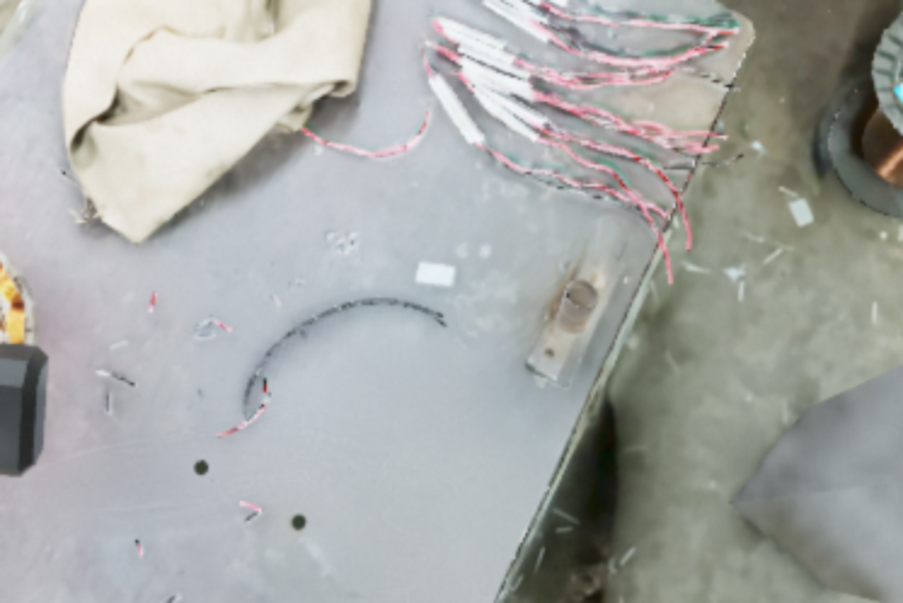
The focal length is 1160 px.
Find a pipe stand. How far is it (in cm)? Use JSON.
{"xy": [582, 311], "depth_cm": 63.9}
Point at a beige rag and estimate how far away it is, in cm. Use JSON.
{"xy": [185, 27], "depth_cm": 73.8}
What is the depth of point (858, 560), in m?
0.99
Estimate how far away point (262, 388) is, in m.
0.71
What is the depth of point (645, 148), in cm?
72.4
